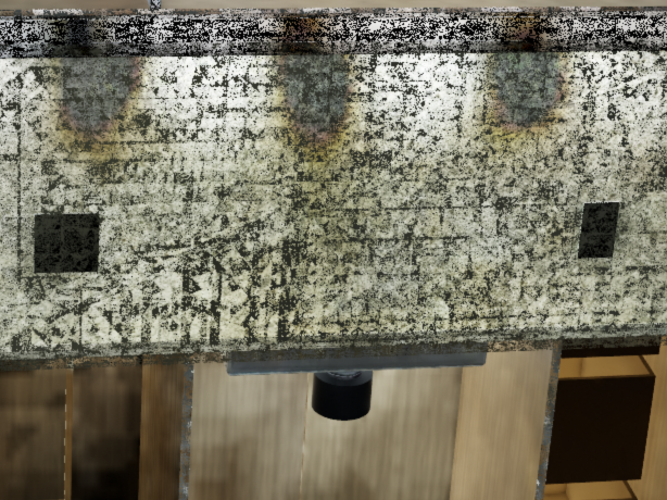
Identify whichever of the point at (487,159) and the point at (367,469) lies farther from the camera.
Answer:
The point at (367,469).
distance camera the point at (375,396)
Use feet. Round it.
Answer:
About 17 feet.
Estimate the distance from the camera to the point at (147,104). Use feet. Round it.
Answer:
About 13 feet.
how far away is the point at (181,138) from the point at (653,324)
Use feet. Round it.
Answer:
About 3 feet.
